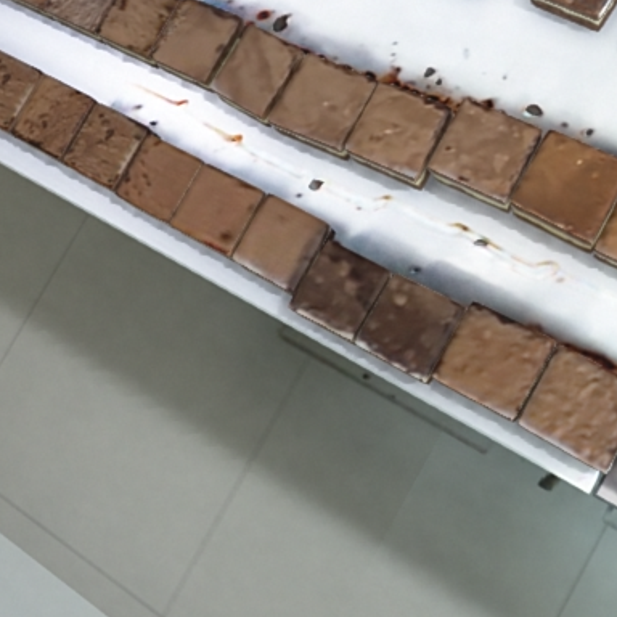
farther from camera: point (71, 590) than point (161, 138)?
Yes
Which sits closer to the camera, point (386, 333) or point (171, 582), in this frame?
Point (386, 333)
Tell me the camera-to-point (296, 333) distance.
1.52 m
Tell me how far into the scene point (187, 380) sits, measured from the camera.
1.57 m
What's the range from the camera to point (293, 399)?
1.50 m
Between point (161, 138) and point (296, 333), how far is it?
0.88 m
